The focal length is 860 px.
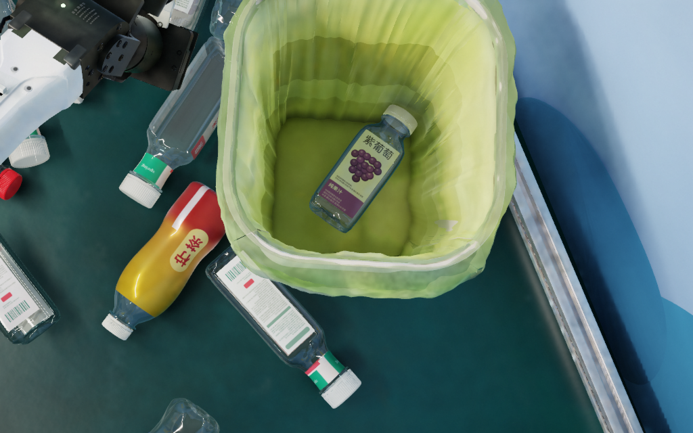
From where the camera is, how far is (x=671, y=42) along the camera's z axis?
659 mm

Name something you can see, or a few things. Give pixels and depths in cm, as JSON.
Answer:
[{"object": "clear plastic bottle", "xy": [260, 309], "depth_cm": 91.1}, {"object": "bin", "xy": [323, 259], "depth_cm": 68.2}]

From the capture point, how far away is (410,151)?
1.004 metres

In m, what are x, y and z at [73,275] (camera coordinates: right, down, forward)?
(-0.302, 0.065, 0.956)

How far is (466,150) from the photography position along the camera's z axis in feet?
2.617

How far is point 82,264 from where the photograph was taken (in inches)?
37.76

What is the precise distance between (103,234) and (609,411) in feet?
1.889

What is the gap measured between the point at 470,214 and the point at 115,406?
0.449m

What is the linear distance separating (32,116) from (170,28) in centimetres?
23.3

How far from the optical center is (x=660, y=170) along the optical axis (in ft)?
2.441

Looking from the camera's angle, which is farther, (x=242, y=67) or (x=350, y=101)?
(x=350, y=101)

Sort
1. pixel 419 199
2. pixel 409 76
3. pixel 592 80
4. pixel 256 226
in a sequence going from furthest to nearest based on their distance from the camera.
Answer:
pixel 419 199, pixel 409 76, pixel 592 80, pixel 256 226

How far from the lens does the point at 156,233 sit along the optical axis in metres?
0.926

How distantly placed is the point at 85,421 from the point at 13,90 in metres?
0.426

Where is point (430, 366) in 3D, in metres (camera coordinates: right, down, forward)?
(0.094, 0.168, 0.972)

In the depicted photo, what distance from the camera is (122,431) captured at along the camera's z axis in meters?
0.933

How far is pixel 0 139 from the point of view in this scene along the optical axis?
0.640 meters

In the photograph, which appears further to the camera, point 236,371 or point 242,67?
point 236,371
